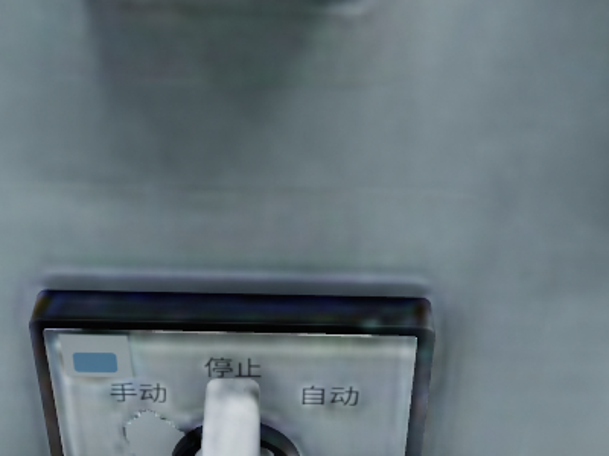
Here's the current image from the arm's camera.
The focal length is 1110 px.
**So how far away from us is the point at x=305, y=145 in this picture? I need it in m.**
0.127 m

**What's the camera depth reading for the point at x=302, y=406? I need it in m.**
0.141 m

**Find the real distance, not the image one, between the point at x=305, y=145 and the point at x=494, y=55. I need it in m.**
0.023 m

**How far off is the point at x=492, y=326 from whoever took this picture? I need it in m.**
0.142 m

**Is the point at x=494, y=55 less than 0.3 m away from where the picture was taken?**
Yes

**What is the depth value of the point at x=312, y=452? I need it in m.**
0.146 m

